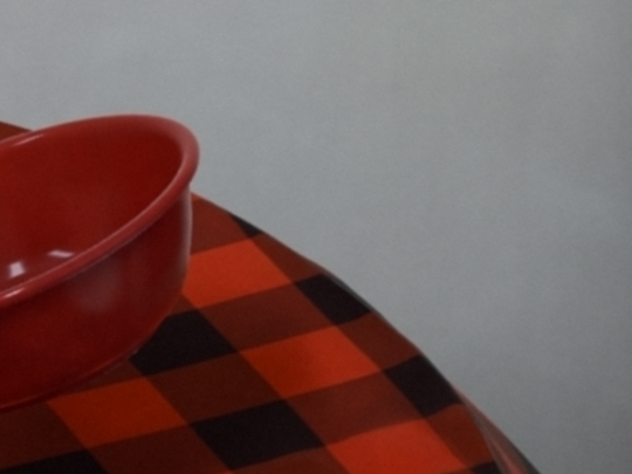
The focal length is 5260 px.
The red bowl at (62, 218) lies at roughly six feet from the camera.
In terms of distance to the camera, between the spot at (320, 97) and the spot at (267, 430) the larger belongs to the spot at (320, 97).
Depth-wise, of the spot at (91, 179) and the spot at (626, 309), the nearer is the spot at (91, 179).
Along the camera's viewing axis, the spot at (289, 452) is six feet out.
The distance from the camera to the spot at (60, 206) is six feet.
The vector from the spot at (550, 369) to the spot at (267, 430) has a length of two feet.
